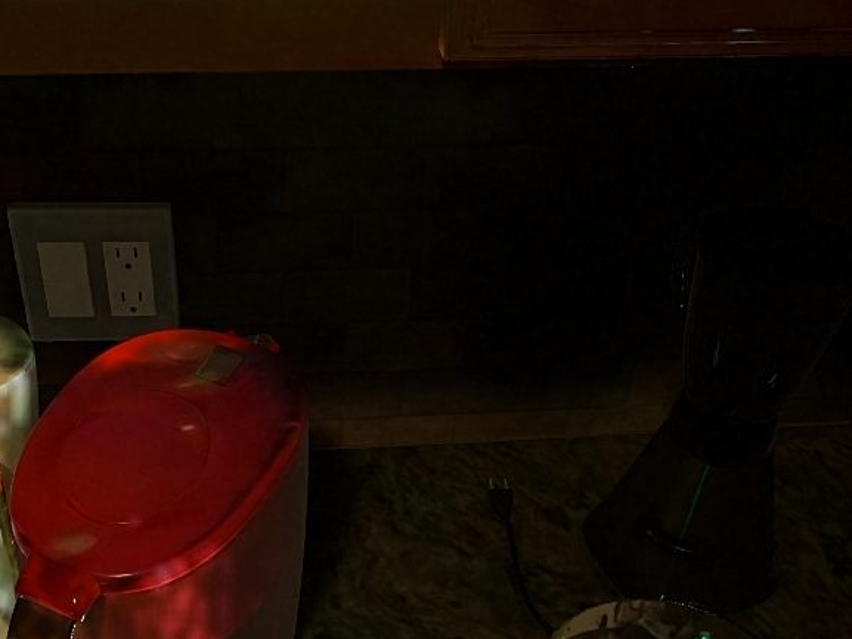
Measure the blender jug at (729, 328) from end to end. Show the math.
Physical size ≈ 14.3 cm
Edge pixels: (688, 398), (801, 211)
Apparent size = √((801 - 688)² + (398 - 211)²) = 218 px
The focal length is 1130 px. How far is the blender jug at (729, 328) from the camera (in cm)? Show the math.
Distance = focal length · physical size / apparent size = 1130 · 14.3 / 218 = 74.1 cm
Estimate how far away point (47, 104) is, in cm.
76.3
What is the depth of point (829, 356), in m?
0.99
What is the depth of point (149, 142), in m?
0.79
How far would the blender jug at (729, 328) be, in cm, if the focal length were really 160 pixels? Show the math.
Distance = focal length · physical size / apparent size = 160 · 14.3 / 218 = 10.5 cm
